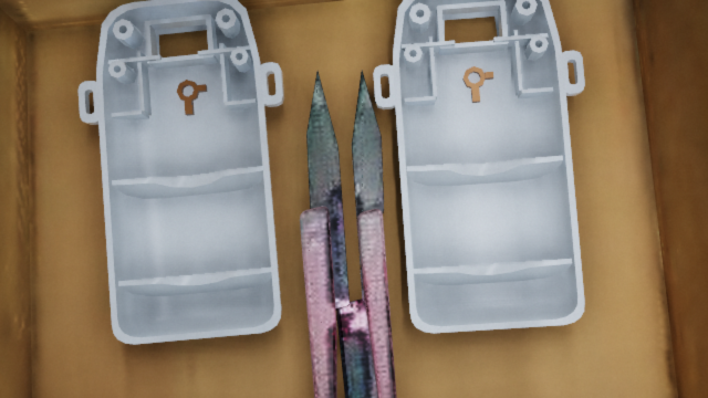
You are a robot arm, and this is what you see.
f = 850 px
Question: From where this photo was taken, how far away is the pink thread snips at x=371, y=325?
Answer: about 0.217 metres

Question: How far does the camera sit from the spot at x=437, y=351?
Answer: about 0.223 metres

Question: Work out how far the spot at x=112, y=19 is from the camera's viewpoint.
Answer: about 0.222 metres

Question: depth of the spot at x=584, y=64
Answer: about 0.228 metres

